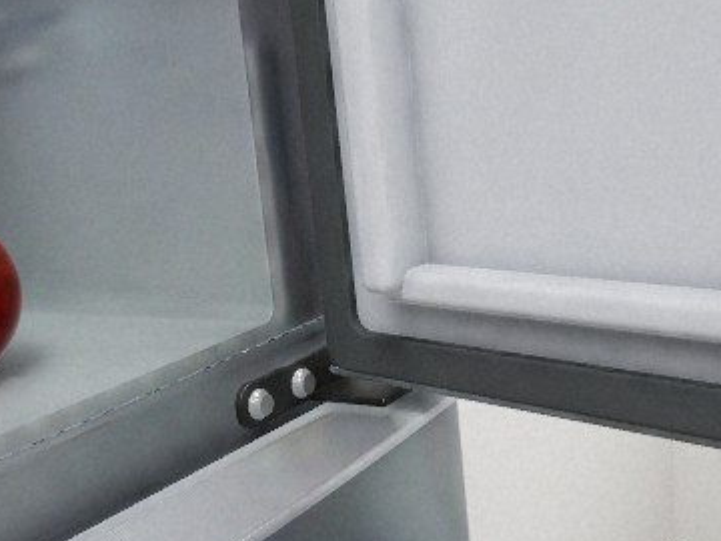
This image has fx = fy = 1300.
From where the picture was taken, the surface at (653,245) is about 46.1 centimeters away.
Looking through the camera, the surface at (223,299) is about 60.3 centimeters away.
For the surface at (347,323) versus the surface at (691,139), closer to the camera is the surface at (691,139).
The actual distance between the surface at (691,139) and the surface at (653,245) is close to 4.1 centimeters.
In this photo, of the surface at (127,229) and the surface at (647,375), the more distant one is the surface at (127,229).
